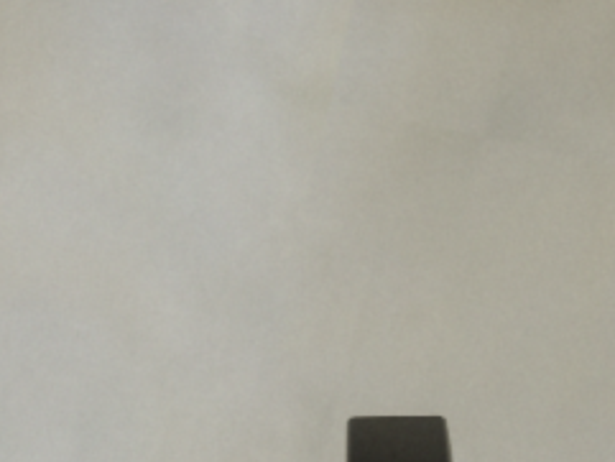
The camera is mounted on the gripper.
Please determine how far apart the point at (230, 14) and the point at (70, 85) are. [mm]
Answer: 17 millimetres
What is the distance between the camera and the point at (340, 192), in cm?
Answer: 23.0 centimetres
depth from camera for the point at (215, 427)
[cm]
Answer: 24.0 centimetres
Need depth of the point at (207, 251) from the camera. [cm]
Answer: 23.3 centimetres
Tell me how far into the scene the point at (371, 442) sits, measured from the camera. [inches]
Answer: 6.2 inches
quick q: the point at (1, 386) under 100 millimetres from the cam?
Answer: no
